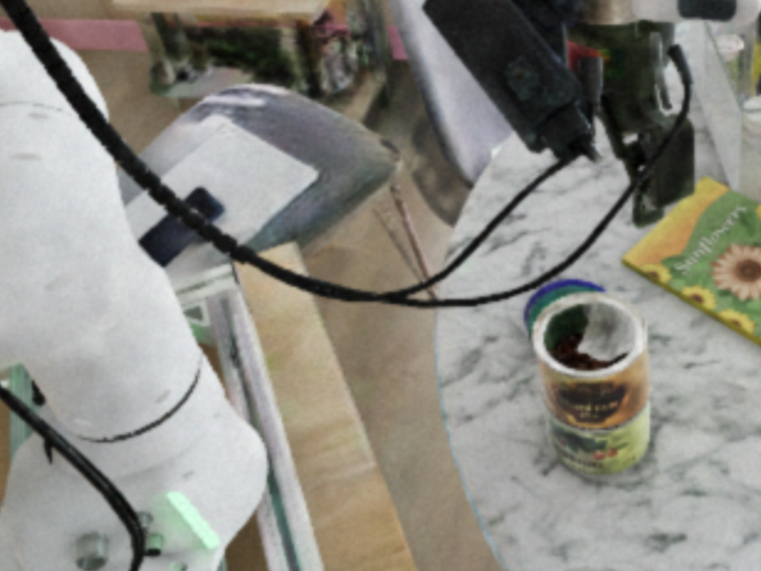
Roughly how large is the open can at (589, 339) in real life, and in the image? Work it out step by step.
Actual size: about 10.3 cm
Opposite edges: (586, 291), (595, 427)
Size in the image = sqrt((595 - 586)^2 + (427 - 291)^2) = 136 px
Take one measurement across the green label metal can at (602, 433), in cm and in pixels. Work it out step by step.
Actual size: about 8.1 cm
Opposite edges: (546, 430), (649, 437)
Size in the image = sqrt((649 - 546)^2 + (437 - 430)^2) = 103 px
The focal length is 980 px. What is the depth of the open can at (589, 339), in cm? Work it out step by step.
Depth = focal length * actual size / size in the image = 980 * 10.3 / 136 = 74.2 cm
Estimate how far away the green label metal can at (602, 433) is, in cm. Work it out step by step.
Depth = focal length * actual size / size in the image = 980 * 8.1 / 103 = 77.1 cm
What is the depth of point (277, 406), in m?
0.92
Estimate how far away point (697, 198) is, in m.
0.96
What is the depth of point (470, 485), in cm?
79.1
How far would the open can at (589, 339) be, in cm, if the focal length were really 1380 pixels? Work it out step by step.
Depth = focal length * actual size / size in the image = 1380 * 10.3 / 136 = 104.5 cm
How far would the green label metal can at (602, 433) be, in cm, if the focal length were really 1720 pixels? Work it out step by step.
Depth = focal length * actual size / size in the image = 1720 * 8.1 / 103 = 135.3 cm
